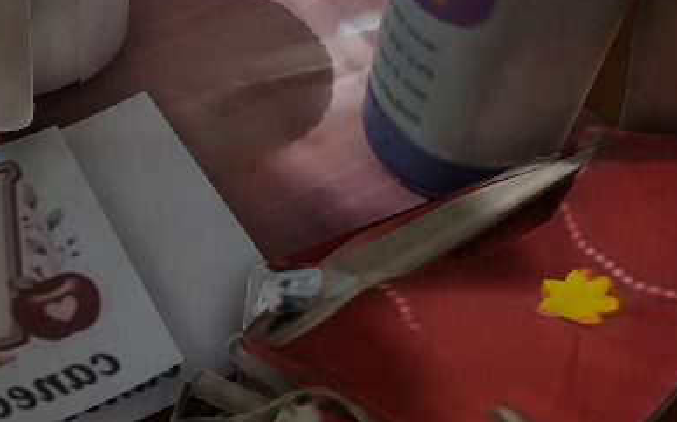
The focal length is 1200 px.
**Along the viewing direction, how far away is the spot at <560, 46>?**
approximately 29.5 cm

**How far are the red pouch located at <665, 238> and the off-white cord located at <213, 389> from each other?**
approximately 11.1 cm

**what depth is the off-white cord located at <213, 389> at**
approximately 26.7 cm

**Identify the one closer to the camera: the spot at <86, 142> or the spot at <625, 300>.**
the spot at <625, 300>

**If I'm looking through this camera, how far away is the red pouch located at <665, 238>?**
approximately 28.6 cm

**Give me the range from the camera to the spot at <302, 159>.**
approximately 34.2 cm

